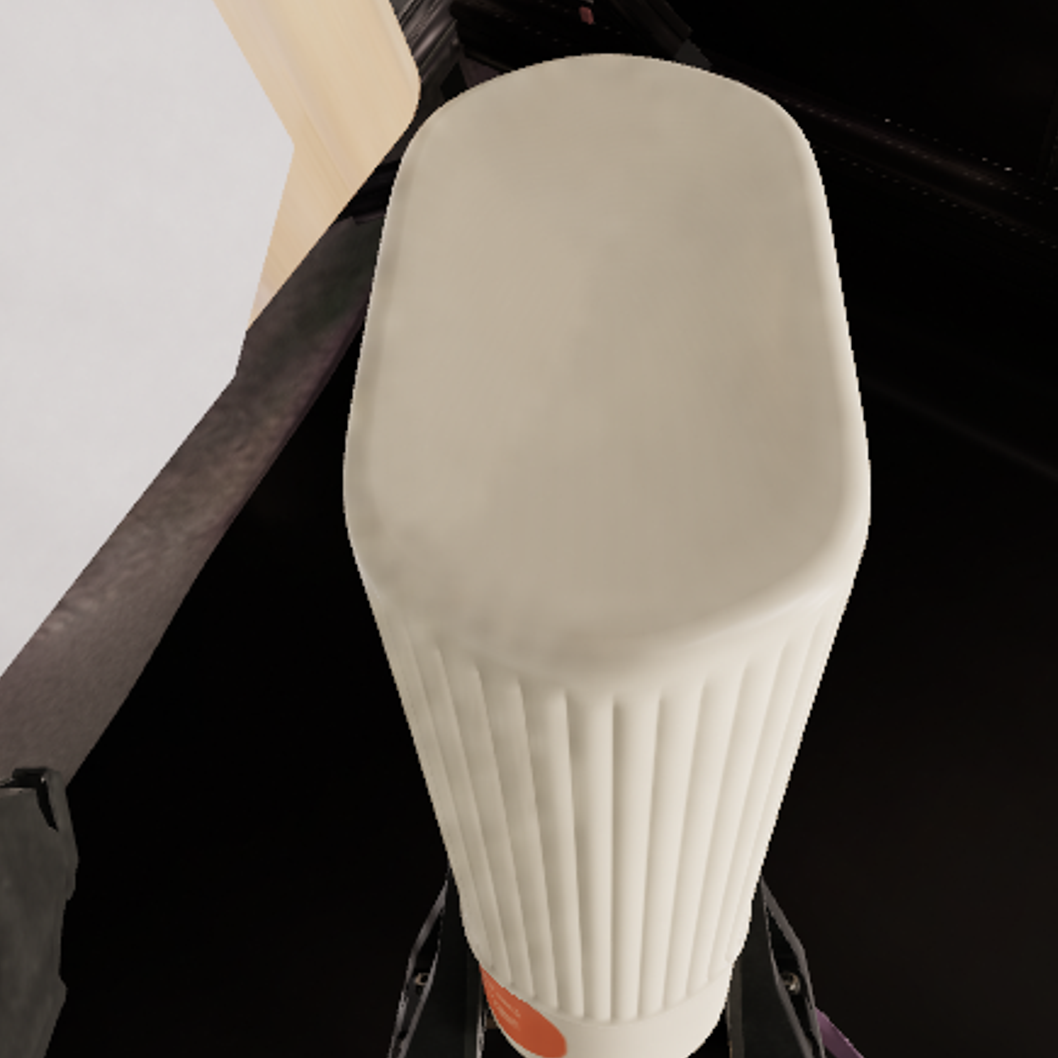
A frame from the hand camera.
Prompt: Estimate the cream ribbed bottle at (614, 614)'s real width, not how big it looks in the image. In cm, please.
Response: 5.0cm

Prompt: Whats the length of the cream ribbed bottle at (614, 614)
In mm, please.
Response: 163mm

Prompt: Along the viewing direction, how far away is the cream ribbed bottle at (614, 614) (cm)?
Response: 11.4cm

